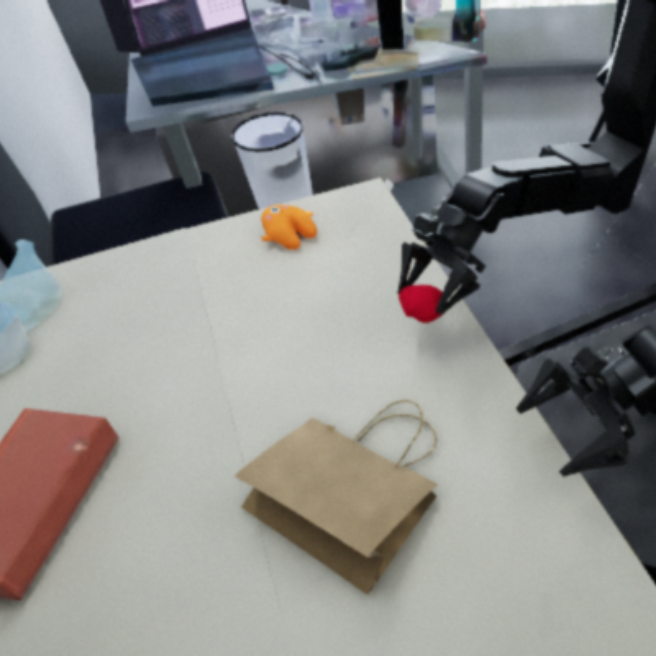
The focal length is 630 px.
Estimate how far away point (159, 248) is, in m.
1.192
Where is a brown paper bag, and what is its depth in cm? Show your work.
Position in the image: (309, 479)
Endpoints: (295, 544), (394, 401)
Span in the image = sqrt((394 - 295)**2 + (544 - 401)**2) = 174 px
Real span ~ 23.4 cm
Depth = focal length * real span / span in the image = 630 * 23.4 / 174 = 84.7 cm
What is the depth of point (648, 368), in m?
0.758
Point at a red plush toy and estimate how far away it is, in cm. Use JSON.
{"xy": [419, 302], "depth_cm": 91.4}
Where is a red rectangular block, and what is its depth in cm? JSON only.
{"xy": [63, 458], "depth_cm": 82.3}
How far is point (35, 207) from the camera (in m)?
1.650
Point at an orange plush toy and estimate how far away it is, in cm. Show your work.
Position in the image: (286, 220)
Endpoints: (261, 217), (316, 235)
Span in the image = sqrt((316 - 261)**2 + (235 - 217)**2) = 58 px
Real span ~ 10.7 cm
Depth = focal length * real span / span in the image = 630 * 10.7 / 58 = 116.2 cm
